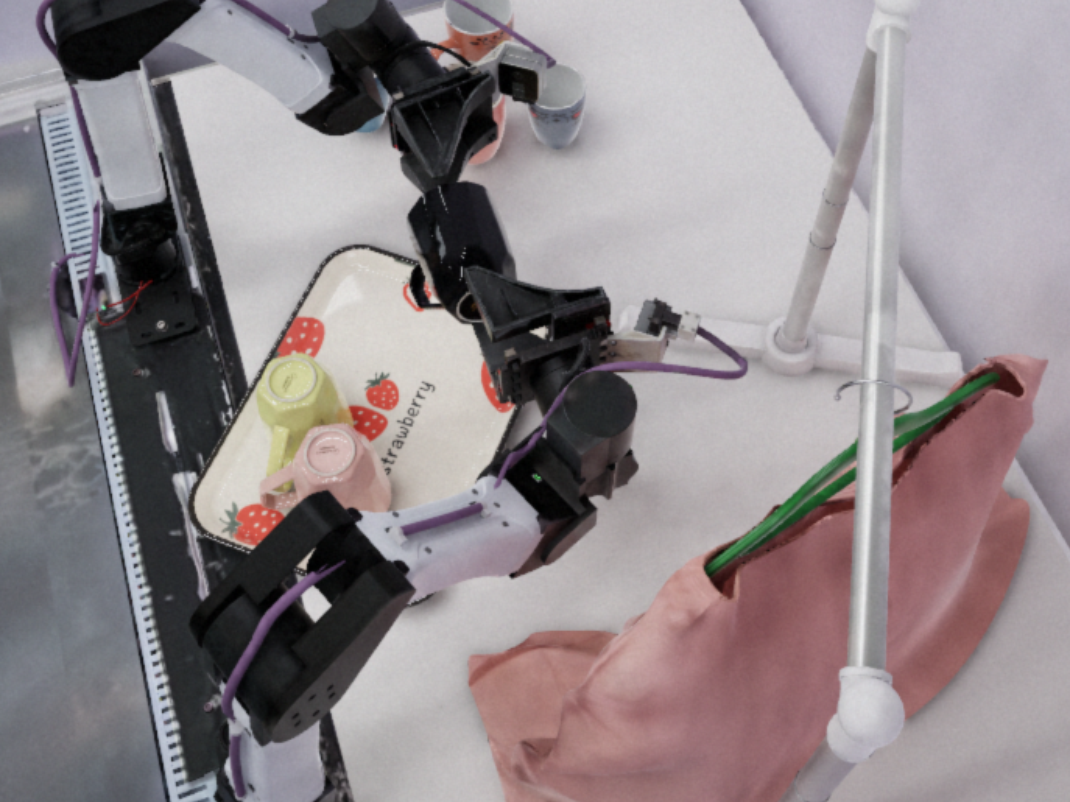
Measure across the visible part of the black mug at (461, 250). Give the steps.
Physical size ≈ 12.9 cm
Opposite edges: (458, 182), (465, 323)
Size in the image = √((465 - 458)² + (323 - 182)²) = 141 px
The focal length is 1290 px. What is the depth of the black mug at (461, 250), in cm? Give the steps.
Distance from the camera = focal length · physical size / size in the image = 1290 · 12.9 / 141 = 118.0 cm
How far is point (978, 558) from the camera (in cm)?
119.7
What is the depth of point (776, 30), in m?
1.635
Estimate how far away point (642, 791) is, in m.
0.975
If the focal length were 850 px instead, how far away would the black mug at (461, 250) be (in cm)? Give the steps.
Distance from the camera = focal length · physical size / size in the image = 850 · 12.9 / 141 = 77.8 cm
